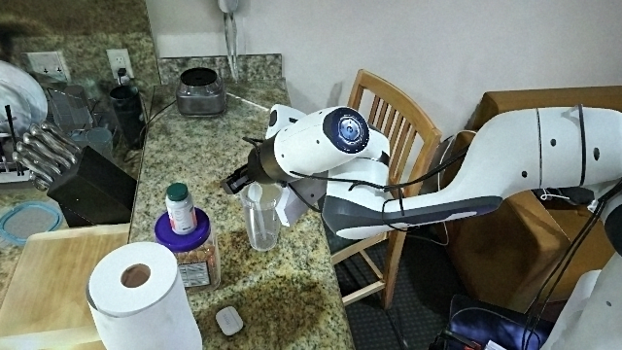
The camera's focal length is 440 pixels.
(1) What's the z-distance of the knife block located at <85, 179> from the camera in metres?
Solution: 1.129 m
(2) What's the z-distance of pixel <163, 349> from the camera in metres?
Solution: 0.699 m
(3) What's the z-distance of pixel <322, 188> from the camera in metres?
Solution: 0.784 m
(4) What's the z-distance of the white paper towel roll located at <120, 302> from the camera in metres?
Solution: 0.650 m
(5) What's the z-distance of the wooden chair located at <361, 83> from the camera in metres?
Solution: 1.692 m
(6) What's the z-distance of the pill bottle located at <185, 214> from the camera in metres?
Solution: 0.857 m
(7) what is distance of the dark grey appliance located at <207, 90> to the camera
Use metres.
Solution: 1.463 m
